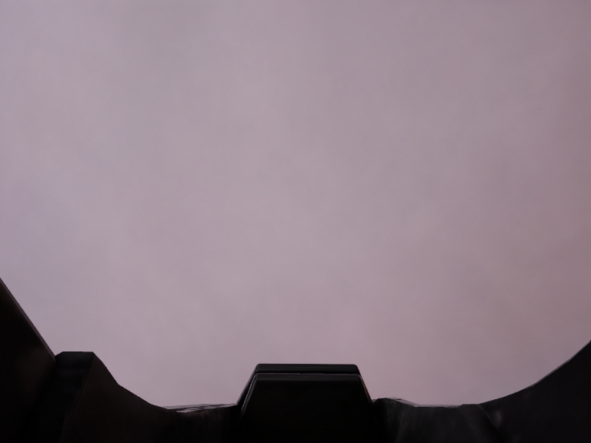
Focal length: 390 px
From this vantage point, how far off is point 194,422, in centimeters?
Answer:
5.8 cm
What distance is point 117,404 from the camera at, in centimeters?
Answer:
3.4 cm
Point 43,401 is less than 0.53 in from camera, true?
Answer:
no
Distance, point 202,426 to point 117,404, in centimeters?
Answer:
3.3 cm
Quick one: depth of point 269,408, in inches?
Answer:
3.3 in
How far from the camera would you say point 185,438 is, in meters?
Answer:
0.054 m
